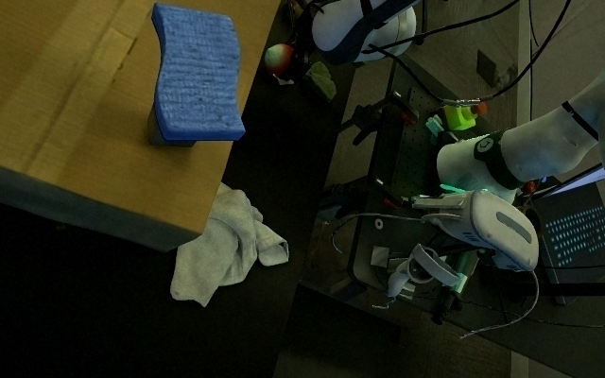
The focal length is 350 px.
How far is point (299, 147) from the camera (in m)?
0.812
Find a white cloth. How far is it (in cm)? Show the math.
Location: (211, 257)
Opposite edges: (171, 293), (261, 215)
Apparent size = √((261 − 171)² + (293 − 215)²) = 119 px
Real size ≈ 22.2 cm
Distance = focal length × real size / apparent size = 350 × 22.2 / 119 = 65.3 cm
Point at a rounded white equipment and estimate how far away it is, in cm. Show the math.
Location: (476, 208)
Opposite edges: (469, 243), (499, 197)
Apparent size = √((499 − 469)² + (243 − 197)²) = 55 px
Real size ≈ 9.3 cm
Distance = focal length × real size / apparent size = 350 × 9.3 / 55 = 59.2 cm
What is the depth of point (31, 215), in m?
0.532
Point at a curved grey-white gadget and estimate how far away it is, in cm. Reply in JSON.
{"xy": [426, 268], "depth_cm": 58.5}
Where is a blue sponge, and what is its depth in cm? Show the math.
Location: (198, 77)
Opposite edges: (196, 10), (200, 140)
Apparent size = √((200 − 196)² + (140 − 10)²) = 130 px
Real size ≈ 11.2 cm
Distance = focal length × real size / apparent size = 350 × 11.2 / 130 = 30.2 cm
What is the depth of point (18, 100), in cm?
33.6
